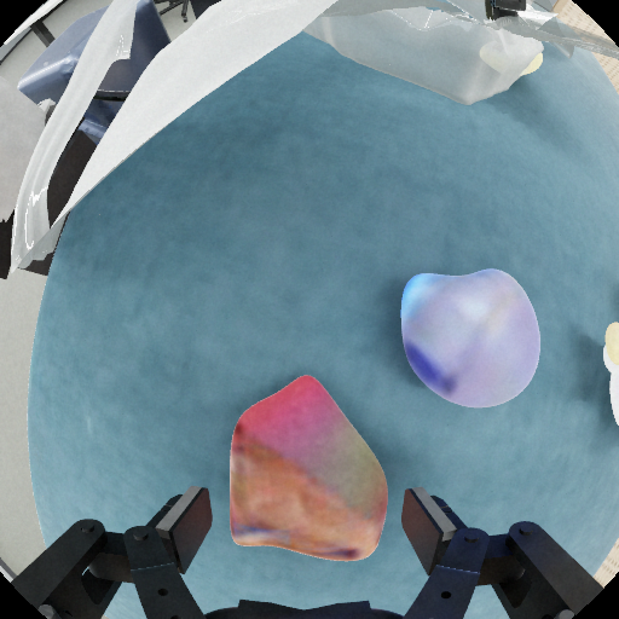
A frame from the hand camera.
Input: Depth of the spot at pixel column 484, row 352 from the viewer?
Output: I'd estimate 88 millimeters.
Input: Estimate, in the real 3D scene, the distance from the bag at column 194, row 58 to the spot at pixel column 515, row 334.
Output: They're about 152 millimeters apart.
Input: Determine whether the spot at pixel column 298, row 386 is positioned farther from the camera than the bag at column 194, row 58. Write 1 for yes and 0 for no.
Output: 1
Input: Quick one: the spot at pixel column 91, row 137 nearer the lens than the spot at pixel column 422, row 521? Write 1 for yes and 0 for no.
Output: 0
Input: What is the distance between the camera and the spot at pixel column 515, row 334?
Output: Close to 87 millimeters.
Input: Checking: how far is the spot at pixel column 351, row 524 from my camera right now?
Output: 96 millimeters, roughly.
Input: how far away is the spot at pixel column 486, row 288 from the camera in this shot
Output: The spot at pixel column 486, row 288 sits about 94 millimeters away.
